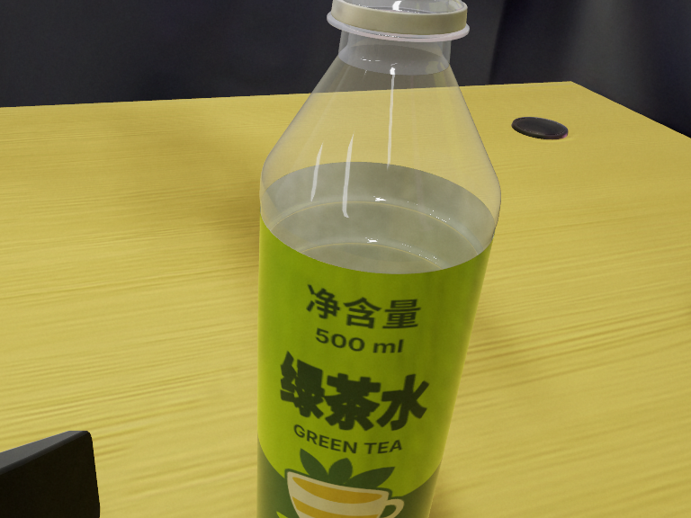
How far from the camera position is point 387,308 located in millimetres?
153

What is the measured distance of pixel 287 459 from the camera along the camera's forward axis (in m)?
0.192

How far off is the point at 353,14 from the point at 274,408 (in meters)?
0.110

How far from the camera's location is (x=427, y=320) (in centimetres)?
15.9

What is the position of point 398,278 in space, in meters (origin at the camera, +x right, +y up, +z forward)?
(0.012, -0.005, 0.149)

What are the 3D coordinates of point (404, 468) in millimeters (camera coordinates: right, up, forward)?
(17, -62, 189)

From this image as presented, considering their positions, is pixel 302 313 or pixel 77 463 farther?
pixel 302 313

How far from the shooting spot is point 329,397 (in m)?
0.171

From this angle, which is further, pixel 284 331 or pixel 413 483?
pixel 413 483

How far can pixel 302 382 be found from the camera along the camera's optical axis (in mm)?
173

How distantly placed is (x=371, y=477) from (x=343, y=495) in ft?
0.036

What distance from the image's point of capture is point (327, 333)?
0.525ft

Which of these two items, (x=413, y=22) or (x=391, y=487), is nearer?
(x=413, y=22)

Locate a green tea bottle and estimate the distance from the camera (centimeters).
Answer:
(392, 290), 15.1 centimeters

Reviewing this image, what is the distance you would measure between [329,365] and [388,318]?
22mm

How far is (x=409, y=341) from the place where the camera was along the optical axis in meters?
0.160

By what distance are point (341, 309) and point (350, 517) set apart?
0.078 metres

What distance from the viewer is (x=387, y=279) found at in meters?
0.149
